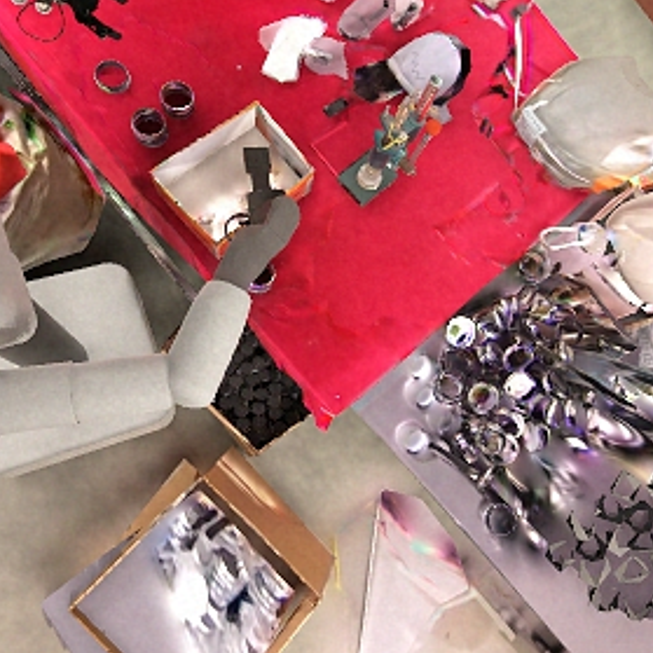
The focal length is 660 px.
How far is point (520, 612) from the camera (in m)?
2.255
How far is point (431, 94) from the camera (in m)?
1.375
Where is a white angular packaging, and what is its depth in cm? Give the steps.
Location: (289, 33)
Edge pixels: (293, 16), (293, 81)
Apparent span = 81 - 16 = 65 px
Real span ≈ 17.1 cm
Depth = focal length * real span / apparent span = 660 * 17.1 / 65 = 173.6 cm
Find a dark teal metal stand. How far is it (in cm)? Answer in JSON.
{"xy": [377, 169], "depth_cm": 153.1}
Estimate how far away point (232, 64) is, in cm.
160.5
